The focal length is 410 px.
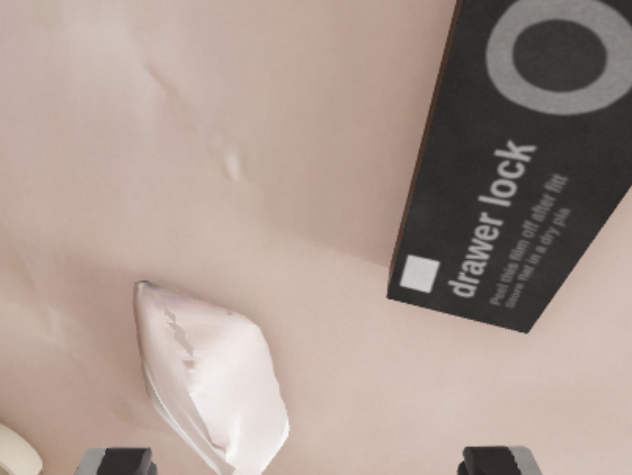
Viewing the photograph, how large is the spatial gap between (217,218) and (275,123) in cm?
5.8

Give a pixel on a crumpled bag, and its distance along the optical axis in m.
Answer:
(210, 380), 0.183 m

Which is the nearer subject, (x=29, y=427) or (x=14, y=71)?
(x=14, y=71)

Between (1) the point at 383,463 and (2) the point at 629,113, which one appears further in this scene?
(1) the point at 383,463

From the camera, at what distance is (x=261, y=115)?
0.514 feet

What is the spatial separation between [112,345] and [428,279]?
0.215 metres

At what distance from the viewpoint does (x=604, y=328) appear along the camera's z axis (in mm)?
179

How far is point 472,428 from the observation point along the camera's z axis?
0.766ft

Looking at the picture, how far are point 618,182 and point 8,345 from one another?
37.6cm

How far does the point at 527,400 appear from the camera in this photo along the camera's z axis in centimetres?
21.2

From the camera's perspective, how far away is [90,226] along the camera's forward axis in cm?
21.4

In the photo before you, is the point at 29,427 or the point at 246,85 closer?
the point at 246,85

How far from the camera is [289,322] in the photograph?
0.721 ft

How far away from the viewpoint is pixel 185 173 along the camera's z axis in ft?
0.592

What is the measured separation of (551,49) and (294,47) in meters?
0.079

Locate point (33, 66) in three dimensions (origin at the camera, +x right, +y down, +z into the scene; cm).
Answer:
(-12.3, -7.5, 16.6)

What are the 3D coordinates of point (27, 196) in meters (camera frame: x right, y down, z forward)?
(-0.155, -0.023, 0.212)

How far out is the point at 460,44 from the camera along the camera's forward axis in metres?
0.111
